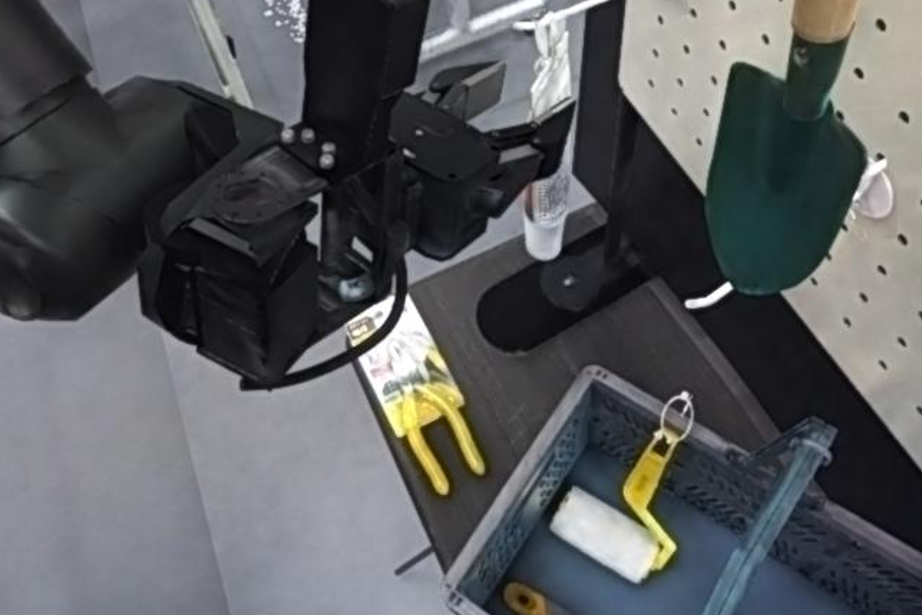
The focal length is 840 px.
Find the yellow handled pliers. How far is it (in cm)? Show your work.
Position in the image: (409, 393)
Opposite edges: (387, 414), (454, 380)
Apparent span = sqrt((454 - 387)^2 + (414 - 380)^2) = 75 px
True span ≈ 7.0 cm
Distance from the camera = focal length * true span / apparent span = 840 * 7.0 / 75 = 78.4 cm
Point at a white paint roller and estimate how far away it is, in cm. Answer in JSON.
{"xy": [587, 519], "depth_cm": 67.5}
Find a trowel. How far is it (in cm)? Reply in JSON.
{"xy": [760, 244], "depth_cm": 32.7}
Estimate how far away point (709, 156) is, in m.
0.535
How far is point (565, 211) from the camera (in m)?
0.620
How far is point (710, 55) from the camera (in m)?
0.483
